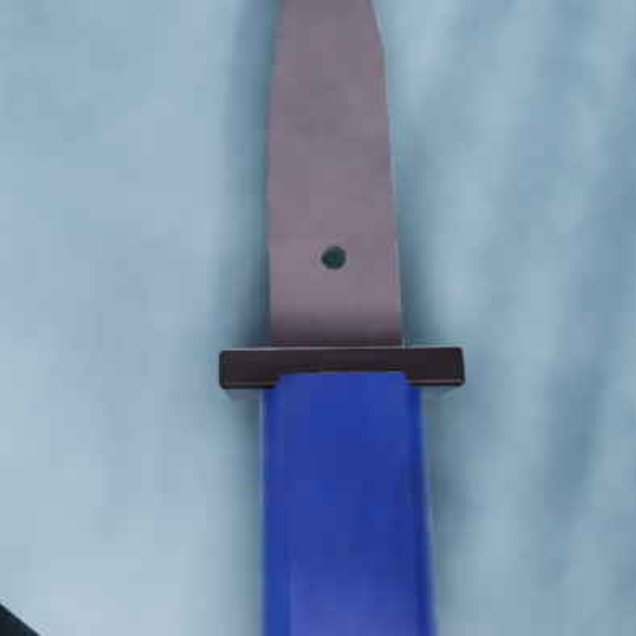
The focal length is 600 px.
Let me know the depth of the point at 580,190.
Around 11.5 cm.
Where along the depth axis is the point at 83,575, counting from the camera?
9.3 cm, roughly.
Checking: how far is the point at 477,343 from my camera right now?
Looks like 10.6 cm.
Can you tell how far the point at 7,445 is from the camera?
Its depth is about 9.7 cm.
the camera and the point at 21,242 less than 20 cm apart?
Yes
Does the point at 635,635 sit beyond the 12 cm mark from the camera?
No
